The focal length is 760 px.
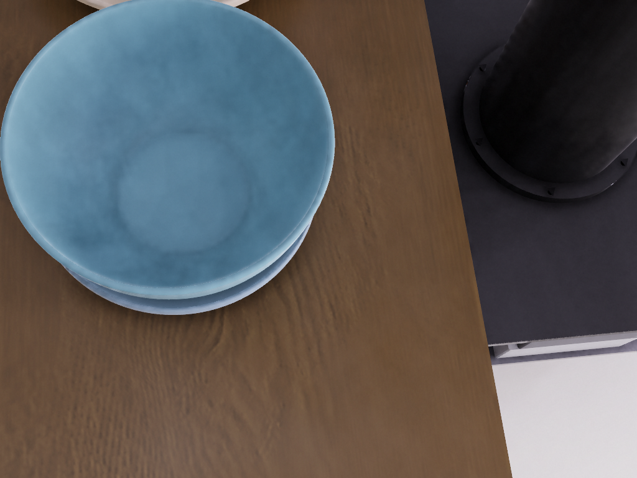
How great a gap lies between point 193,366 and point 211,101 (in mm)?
135

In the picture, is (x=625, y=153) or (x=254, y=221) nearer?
(x=254, y=221)

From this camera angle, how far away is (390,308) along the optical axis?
1.269 feet

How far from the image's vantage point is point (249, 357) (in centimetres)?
37.3

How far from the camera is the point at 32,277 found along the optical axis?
0.38 metres

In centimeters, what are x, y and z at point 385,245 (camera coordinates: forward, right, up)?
(39.8, 3.5, -0.3)

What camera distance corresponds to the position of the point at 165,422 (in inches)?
14.18

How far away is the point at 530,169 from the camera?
76.9 cm

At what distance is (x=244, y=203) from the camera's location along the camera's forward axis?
0.39 metres

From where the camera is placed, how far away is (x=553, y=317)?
0.75 metres

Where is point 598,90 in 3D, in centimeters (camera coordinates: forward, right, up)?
(62.0, 22.7, 12.1)

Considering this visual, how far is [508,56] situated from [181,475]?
512 mm

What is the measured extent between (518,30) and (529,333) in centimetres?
28.6

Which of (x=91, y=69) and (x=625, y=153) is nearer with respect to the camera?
(x=91, y=69)

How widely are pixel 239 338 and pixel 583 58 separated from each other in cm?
38.5

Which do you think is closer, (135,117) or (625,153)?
(135,117)

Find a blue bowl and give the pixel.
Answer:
(163, 124)

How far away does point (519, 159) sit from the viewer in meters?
0.77
